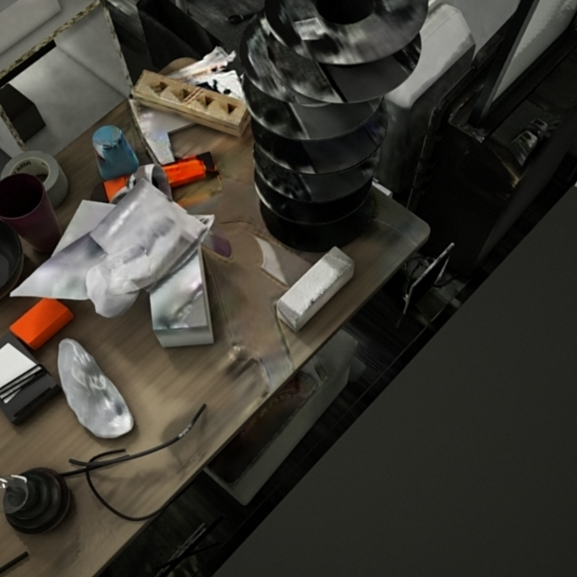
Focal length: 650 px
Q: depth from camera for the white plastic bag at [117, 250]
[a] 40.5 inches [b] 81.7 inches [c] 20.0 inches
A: [a] 40.5 inches
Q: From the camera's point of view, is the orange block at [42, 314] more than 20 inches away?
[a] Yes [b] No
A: [a] Yes
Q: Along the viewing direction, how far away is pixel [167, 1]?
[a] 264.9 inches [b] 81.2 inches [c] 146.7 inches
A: [b] 81.2 inches
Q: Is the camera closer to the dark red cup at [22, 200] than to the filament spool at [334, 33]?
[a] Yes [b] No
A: [b] No
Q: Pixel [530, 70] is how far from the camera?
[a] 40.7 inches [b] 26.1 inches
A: [a] 40.7 inches
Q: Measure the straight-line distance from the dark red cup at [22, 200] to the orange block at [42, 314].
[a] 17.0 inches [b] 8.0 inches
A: [b] 8.0 inches
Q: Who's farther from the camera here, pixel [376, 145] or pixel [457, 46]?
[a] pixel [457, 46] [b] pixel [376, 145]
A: [a] pixel [457, 46]
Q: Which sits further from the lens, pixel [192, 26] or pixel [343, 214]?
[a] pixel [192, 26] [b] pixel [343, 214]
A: [a] pixel [192, 26]
